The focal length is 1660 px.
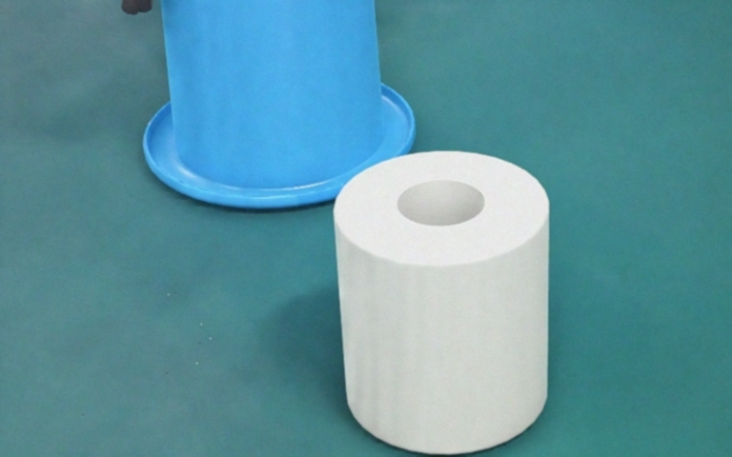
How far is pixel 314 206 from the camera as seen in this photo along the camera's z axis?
43.3 cm

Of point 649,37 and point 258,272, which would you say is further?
point 649,37

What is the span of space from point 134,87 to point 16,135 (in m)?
0.041

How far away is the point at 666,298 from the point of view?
389 millimetres

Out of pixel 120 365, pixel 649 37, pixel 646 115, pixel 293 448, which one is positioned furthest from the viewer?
pixel 649 37

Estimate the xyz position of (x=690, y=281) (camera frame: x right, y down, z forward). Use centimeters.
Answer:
(7.7, 1.3, 39.5)

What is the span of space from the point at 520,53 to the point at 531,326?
0.181 metres

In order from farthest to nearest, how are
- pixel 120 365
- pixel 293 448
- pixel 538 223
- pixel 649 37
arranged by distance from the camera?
pixel 649 37
pixel 120 365
pixel 293 448
pixel 538 223

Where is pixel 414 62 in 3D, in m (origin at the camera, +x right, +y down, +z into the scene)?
(0.014, -0.050, 0.500)

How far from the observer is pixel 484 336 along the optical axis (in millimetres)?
329

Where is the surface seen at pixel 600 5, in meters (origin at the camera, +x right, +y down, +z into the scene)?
(0.075, -0.071, 0.528)

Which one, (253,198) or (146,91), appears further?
(146,91)

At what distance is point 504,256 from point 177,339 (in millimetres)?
97

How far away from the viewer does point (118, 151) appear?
0.463 m

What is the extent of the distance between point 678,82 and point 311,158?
0.118 metres

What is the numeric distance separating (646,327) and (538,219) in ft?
0.209

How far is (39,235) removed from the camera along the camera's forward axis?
427mm

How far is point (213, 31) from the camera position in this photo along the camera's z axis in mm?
416

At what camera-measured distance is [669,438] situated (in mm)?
347

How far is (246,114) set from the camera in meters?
0.425

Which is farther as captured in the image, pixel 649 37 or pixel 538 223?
pixel 649 37

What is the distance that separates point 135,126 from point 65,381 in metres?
0.120

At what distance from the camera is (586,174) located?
0.439 metres
